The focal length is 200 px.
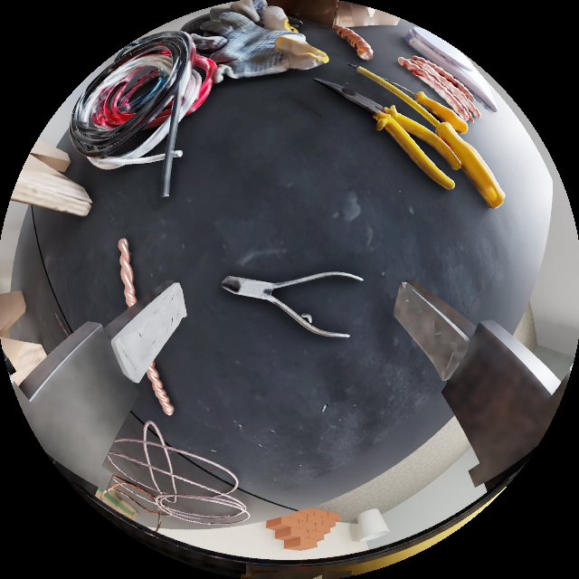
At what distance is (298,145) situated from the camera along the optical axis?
0.140 m

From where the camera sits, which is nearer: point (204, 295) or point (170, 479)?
point (204, 295)

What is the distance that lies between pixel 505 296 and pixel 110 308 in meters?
0.457

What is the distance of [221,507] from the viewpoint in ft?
0.574

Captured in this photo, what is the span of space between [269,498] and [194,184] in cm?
38.3

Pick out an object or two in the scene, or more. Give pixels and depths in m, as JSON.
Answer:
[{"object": "yellow long-nose pliers", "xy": [393, 118], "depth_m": 0.127}, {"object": "wooden block", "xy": [81, 202], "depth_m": 0.121}, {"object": "grey work gloves", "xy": [296, 60], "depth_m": 0.112}, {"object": "long yellow screwdriver", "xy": [481, 172], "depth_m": 0.117}]

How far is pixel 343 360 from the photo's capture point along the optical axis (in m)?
0.154

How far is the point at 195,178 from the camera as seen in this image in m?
0.141

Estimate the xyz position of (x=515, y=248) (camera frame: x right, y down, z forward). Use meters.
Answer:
(0.309, -0.056, 0.147)

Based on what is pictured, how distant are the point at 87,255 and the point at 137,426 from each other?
0.214 metres

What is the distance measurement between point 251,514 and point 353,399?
0.960 ft

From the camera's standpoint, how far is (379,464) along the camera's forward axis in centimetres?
16.6

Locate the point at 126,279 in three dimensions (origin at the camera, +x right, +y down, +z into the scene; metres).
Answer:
(-0.143, -0.009, 0.136)

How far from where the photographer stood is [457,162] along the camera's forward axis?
0.417 feet

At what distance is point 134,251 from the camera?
0.145m

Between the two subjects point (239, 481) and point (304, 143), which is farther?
point (239, 481)

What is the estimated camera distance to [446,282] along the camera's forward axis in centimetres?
14.9
